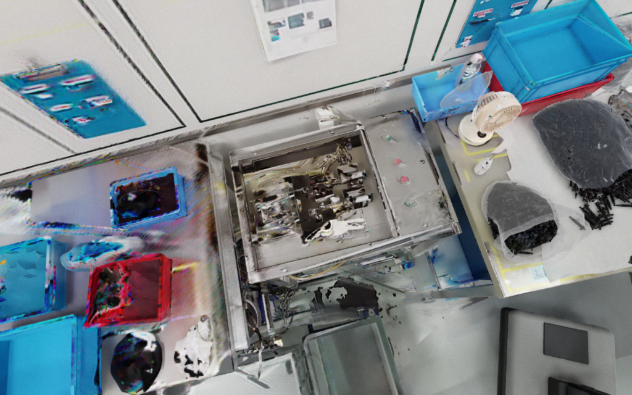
Question: Find the distance between the blue crate located at (x=582, y=32) and the beige desk fan located at (x=492, y=116).
Answer: distance from the blue crate located at (x=582, y=32) to the beige desk fan located at (x=492, y=116) is roughly 530 mm

Question: What's the depth to the blue crate located at (x=582, y=32)?
Answer: The blue crate located at (x=582, y=32) lies at roughly 1120 mm from the camera.

Question: Tell me by how much the point at (x=327, y=382) is farther from the camera than the beige desk fan located at (x=492, y=116).
Answer: Relative to the beige desk fan located at (x=492, y=116), the point at (x=327, y=382) is further back by 688 mm.

Question: Estimate depth: the point at (x=532, y=373).
Answer: The point at (x=532, y=373) lies at roughly 1555 mm from the camera.

